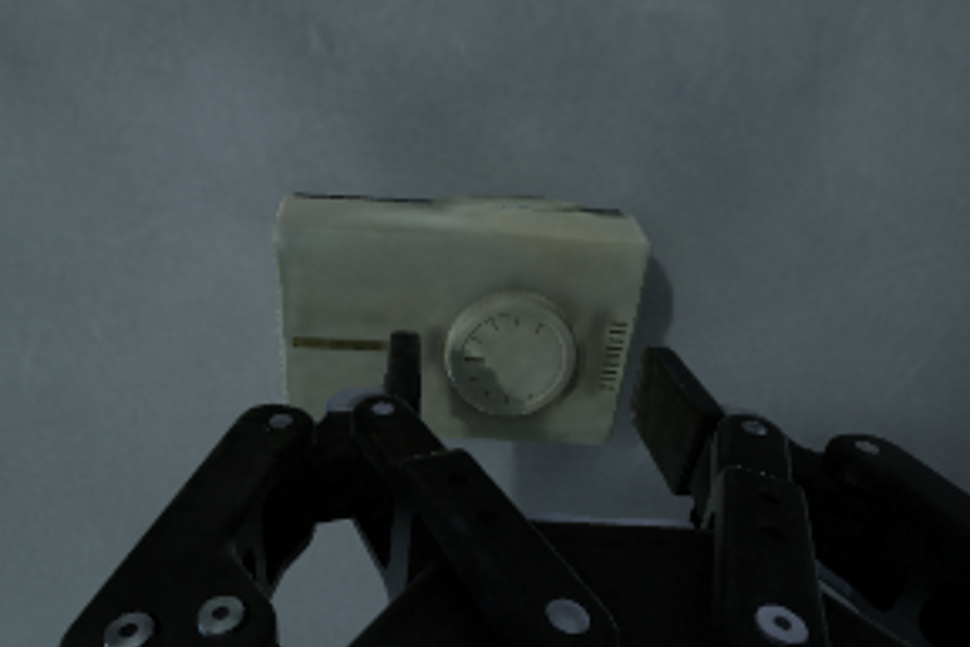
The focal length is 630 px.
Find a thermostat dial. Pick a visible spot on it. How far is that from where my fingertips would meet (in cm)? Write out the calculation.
Where the fingertips would meet: pixel (529, 362), depth ≈ 17.1 cm
Thermostat dial: pixel (530, 331), depth ≈ 18.4 cm
Ahead = object depth - fingertip depth = 18.4 - 17.1 = 1.3 cm
Right of the fingertips ≈ 0.4 cm
Down from the fingertips ≈ -0.9 cm
Total distance = √(ahead² + right² + down²) = √(1.3² + 0.4² + (-0.9)²) = 1.6 cm
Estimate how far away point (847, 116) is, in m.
0.203
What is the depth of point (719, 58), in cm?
19.5
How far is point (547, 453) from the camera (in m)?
0.263
